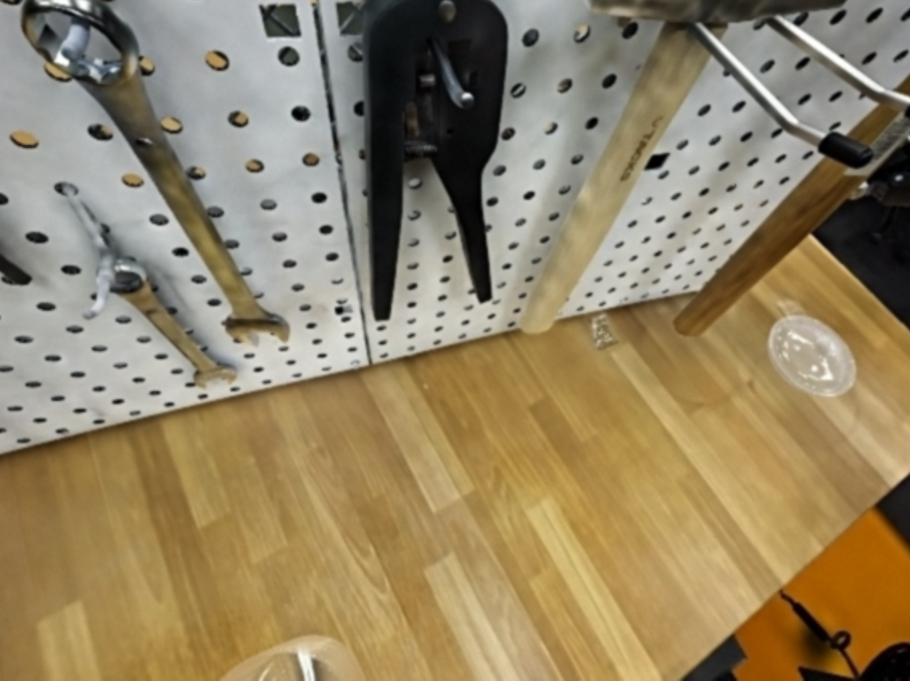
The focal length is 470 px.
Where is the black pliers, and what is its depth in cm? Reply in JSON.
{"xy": [413, 86], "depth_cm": 18.4}
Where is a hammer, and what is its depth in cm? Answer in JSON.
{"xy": [814, 189], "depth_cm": 26.7}
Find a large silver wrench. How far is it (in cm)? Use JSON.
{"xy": [121, 86], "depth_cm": 14.1}
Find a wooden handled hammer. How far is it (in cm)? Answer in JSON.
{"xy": [661, 94], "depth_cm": 19.9}
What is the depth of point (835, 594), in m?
1.11
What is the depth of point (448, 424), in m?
0.42
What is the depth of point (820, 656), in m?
1.05
